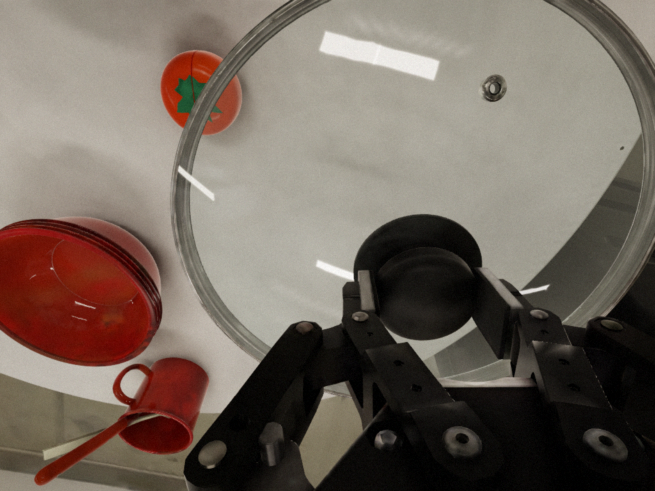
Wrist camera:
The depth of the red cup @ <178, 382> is 0.439 meters.
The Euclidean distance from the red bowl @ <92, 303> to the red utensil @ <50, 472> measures 0.157 meters.
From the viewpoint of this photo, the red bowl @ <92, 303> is 0.400 meters away.
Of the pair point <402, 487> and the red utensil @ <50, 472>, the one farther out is the red utensil @ <50, 472>.
